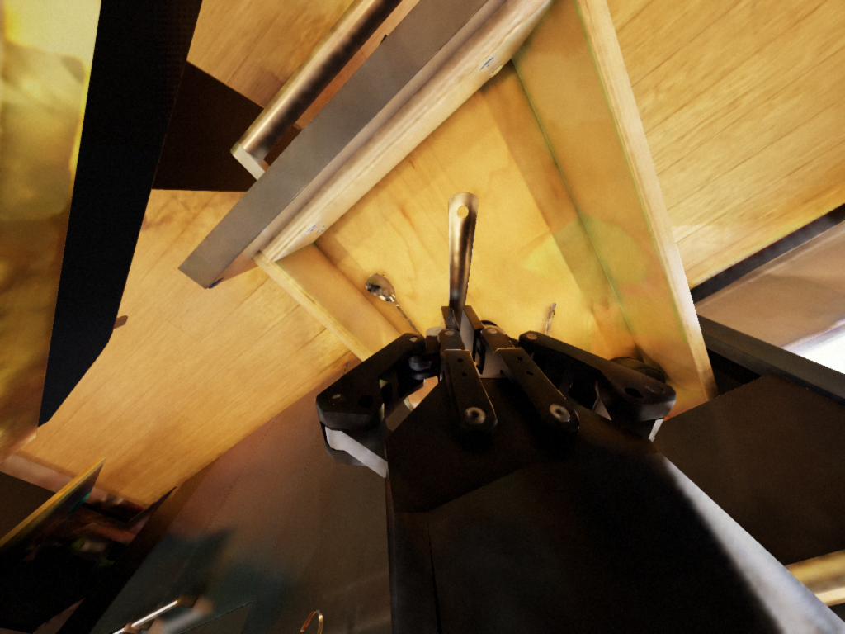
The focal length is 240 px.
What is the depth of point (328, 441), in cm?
8.7
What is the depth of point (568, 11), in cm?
14.0
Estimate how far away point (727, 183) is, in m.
0.811
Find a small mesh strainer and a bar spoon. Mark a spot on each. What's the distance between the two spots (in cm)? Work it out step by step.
Small mesh strainer: at (458, 257), depth ≈ 14.9 cm
Bar spoon: at (387, 289), depth ≈ 28.5 cm
Difference in the image plane ≈ 6.3 cm
Depth difference = 28.5 - 14.9 = 13.6 cm
Total distance = sqrt(difference in the image plane^2 + depth difference^2) = sqrt(6.3^2 + 13.6^2) = 15.0 cm
